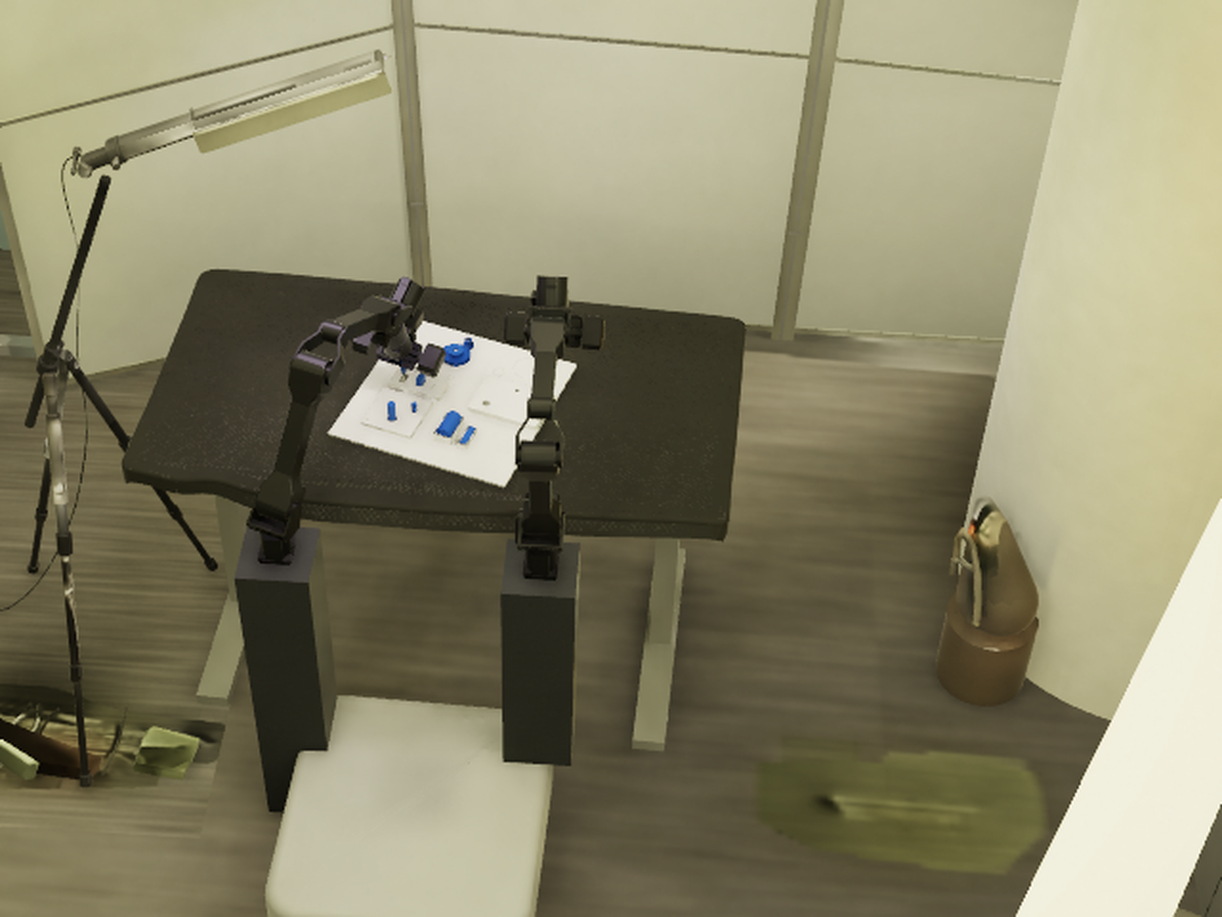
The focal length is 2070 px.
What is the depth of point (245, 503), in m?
4.054
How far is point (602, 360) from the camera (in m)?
4.324
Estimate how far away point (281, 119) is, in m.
3.687
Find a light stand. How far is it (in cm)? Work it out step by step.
Pixel: (241, 109)
Endpoints: (70, 170), (383, 72)
Apparent span = sqrt((383 - 70)**2 + (170 - 72)**2) = 328 px
True span ~ 60.8 cm
Depth = focal length * true span / apparent span = 2070 * 60.8 / 328 = 383.7 cm
